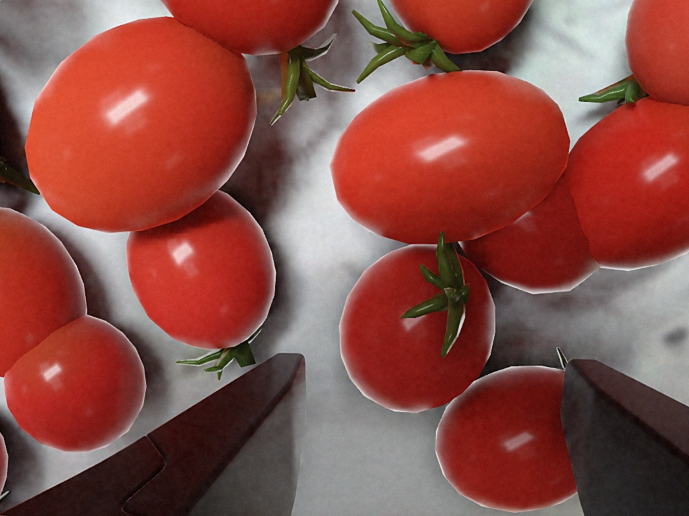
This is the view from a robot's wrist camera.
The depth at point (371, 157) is 104 millimeters.
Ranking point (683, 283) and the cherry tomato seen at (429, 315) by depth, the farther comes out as point (683, 283).
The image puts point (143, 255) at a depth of 114 millimeters.
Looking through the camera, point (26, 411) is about 121 millimeters away.
